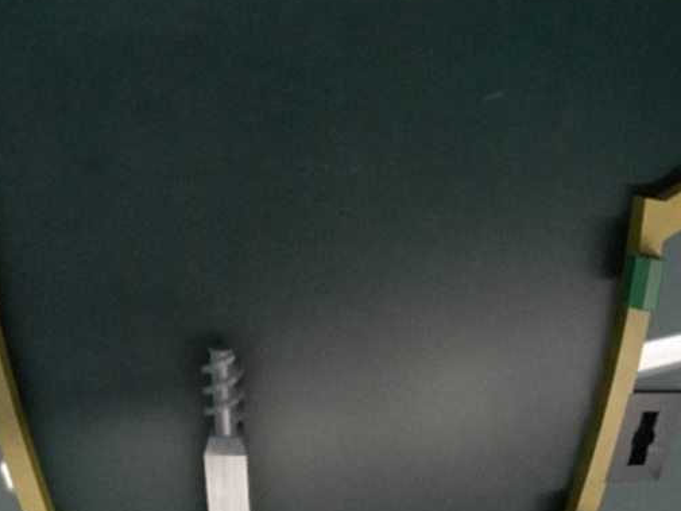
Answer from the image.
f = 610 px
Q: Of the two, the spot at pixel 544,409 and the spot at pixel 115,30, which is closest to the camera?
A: In the depth comparison of the spot at pixel 544,409 and the spot at pixel 115,30, the closer one is the spot at pixel 115,30.
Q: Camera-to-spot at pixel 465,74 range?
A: The distance between the camera and the spot at pixel 465,74 comes out to 12.9 centimeters.
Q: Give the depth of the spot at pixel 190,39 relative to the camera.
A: From where the picture was taken, the spot at pixel 190,39 is about 12.3 centimeters away.
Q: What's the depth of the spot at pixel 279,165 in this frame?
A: From the viewpoint of this photo, the spot at pixel 279,165 is 13.0 centimeters away.
